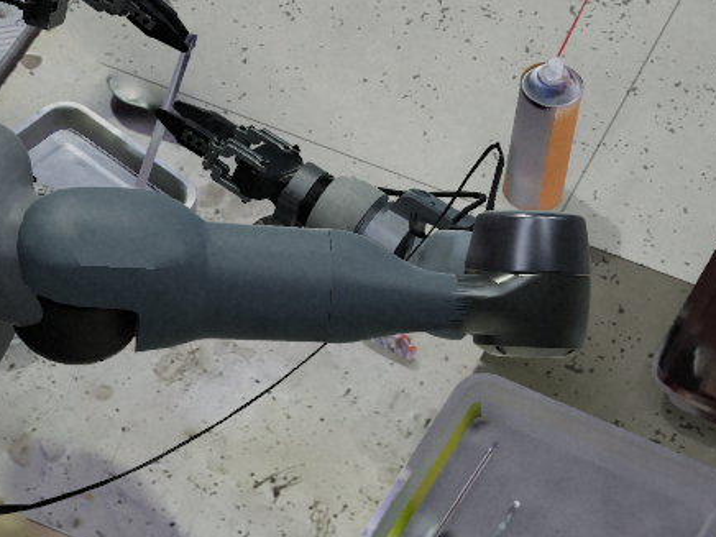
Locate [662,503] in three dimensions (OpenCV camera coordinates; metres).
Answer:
(0.302, 0.233, 3.597)

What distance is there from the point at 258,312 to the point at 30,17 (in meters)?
0.575

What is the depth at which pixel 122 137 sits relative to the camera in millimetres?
3834

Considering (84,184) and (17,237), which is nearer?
(17,237)

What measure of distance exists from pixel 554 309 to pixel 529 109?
100.7 centimetres

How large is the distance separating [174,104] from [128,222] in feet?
1.779

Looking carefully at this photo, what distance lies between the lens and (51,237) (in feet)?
8.860

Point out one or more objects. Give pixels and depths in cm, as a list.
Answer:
- orange grey spray can (549, 84): 373.4 cm

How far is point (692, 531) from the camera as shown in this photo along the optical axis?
140.79 inches

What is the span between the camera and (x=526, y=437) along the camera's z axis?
11.935 ft

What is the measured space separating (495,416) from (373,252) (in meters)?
0.907

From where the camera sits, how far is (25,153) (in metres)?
2.777

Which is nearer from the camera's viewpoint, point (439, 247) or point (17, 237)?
point (17, 237)

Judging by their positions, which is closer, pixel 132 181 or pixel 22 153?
pixel 22 153

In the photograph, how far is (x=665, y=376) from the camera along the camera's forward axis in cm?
365.7

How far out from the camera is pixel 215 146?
3168 mm

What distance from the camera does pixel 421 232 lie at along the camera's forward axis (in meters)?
3.044

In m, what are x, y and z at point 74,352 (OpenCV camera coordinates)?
(-0.215, 0.064, 2.747)
